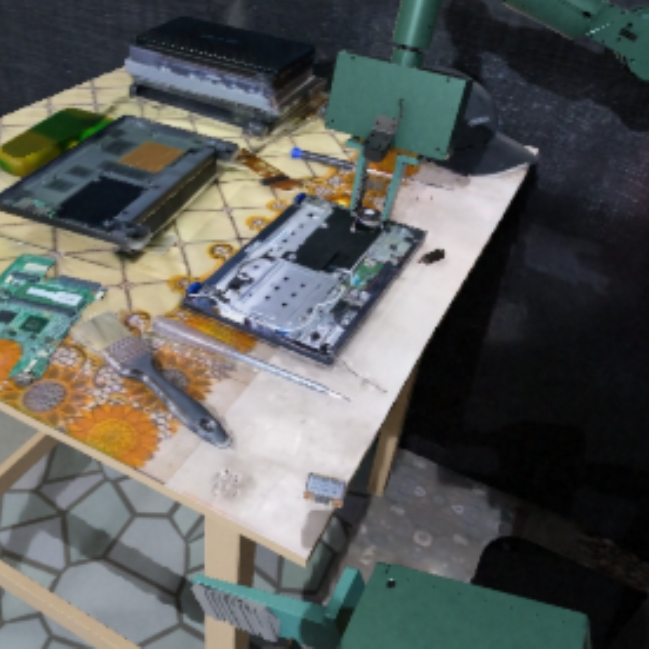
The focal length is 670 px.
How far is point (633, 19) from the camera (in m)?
0.716
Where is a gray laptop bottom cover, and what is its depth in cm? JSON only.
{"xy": [95, 175], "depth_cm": 83.2}
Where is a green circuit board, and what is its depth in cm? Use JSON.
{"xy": [22, 316], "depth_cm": 66.4}
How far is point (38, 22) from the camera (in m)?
1.644
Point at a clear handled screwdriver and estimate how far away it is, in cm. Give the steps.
Position in the image: (168, 325)
Edge pixels: (150, 321), (352, 401)
Span in the image = sqrt((352 - 150)**2 + (401 - 321)**2) = 217 px
Actual span ~ 20.7 cm
Depth = focal length * actual span / span in the image = 670 * 20.7 / 217 = 63.9 cm
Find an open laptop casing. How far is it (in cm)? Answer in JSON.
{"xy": [276, 280], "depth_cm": 72.5}
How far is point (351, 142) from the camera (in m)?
0.790
